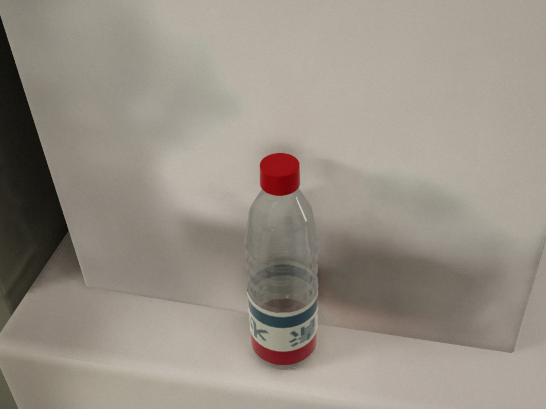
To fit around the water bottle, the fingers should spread 60 mm.
